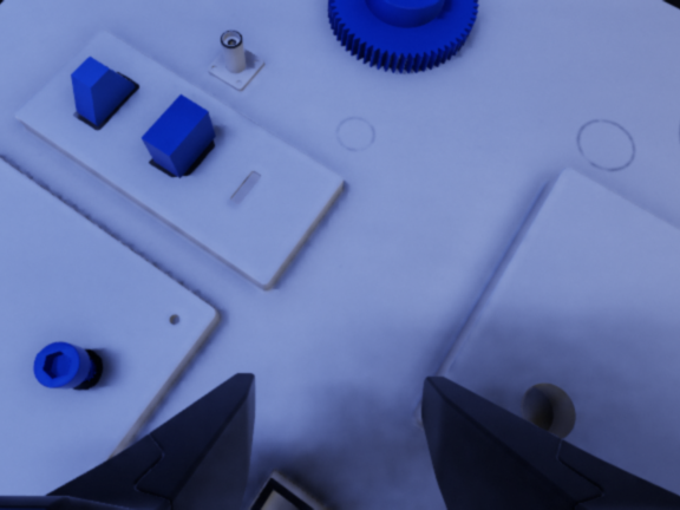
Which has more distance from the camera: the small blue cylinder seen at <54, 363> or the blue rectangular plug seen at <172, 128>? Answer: blue rectangular plug
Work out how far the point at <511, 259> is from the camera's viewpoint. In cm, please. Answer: 16.9
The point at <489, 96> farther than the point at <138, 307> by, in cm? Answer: 4.8
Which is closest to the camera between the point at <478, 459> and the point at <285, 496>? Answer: point at <478, 459>
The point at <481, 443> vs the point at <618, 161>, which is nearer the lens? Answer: point at <481, 443>
